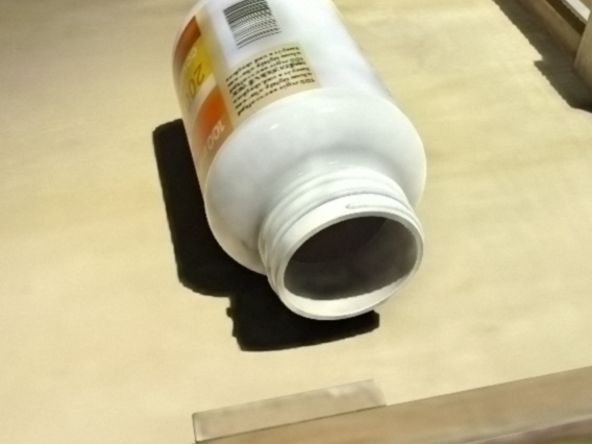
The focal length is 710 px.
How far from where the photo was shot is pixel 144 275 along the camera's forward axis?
0.639 feet

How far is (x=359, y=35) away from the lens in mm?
288

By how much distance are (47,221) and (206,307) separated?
60 millimetres

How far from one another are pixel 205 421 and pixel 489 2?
0.254 m

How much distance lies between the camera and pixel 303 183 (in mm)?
155

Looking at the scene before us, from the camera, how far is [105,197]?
21.8cm

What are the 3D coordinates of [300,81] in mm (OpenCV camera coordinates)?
(1, -32, 164)

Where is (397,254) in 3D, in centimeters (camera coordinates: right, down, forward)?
(2.4, 0.8, 17.1)

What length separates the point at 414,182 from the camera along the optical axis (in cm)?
17.4

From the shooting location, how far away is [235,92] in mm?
171

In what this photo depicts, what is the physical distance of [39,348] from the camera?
0.177 meters

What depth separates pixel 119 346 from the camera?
17.7cm

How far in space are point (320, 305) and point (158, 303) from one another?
0.150 feet

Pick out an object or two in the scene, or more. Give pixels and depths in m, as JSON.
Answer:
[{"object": "white bottle", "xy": [302, 124], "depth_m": 0.156}]
